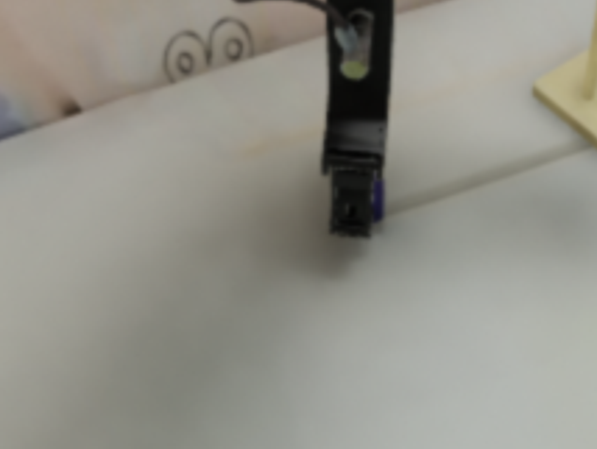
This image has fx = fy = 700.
I need the depth offset of the surface at <562, 87> relative to the surface at <369, 160>, please. Answer in a sentence. -> How much farther the surface at <562, 87> is than the surface at <369, 160> from the camera: 12 cm.
Report the depth value at the surface at <378, 71>. Answer in a sentence. -> The camera is separated from the surface at <378, 71> by 27 cm.
Is the surface at <352, 1> nearer the camera than the surface at <592, 73> is? (yes/no) -> yes
depth of the surface at <389, 4>
Answer in a sentence. -> The surface at <389, 4> has a depth from the camera of 24 cm.
distance from the surface at <592, 73> to the surface at <389, 4>? Reply in plain English. -> Straight-line distance, the surface at <592, 73> to the surface at <389, 4>: 19 cm.
